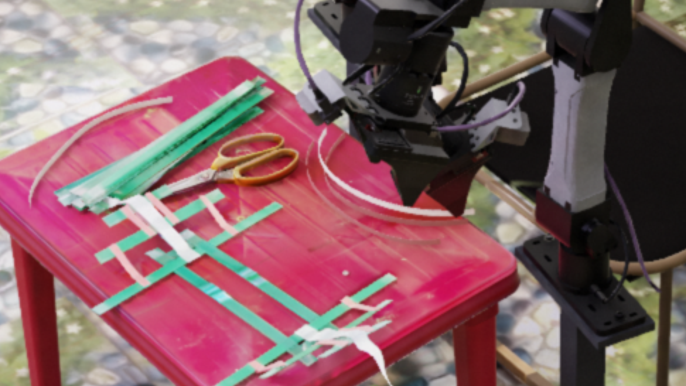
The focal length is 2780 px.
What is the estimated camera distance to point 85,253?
3.56 metres

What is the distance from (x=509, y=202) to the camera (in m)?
3.85

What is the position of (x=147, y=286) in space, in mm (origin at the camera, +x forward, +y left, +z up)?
(3492, 245, -117)

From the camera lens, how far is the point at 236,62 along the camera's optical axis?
3875 mm

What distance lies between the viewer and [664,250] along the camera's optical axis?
3.76m

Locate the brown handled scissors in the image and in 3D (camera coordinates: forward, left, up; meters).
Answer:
(259, 160), at (3.679, 0.111, 0.043)

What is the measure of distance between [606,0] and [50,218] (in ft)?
2.84

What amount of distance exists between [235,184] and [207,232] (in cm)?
10.3

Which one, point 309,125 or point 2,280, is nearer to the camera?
point 309,125

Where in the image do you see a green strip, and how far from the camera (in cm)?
(184, 147), 370.0 cm

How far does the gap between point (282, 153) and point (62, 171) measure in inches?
11.55

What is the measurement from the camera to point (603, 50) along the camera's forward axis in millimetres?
3175

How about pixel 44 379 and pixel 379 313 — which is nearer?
pixel 379 313

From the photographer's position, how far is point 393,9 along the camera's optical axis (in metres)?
2.98

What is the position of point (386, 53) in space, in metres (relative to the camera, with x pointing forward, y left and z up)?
(2.988, -0.047, 0.151)

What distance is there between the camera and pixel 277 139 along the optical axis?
12.193ft

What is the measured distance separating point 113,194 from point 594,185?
2.227 ft

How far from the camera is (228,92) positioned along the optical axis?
12.538ft
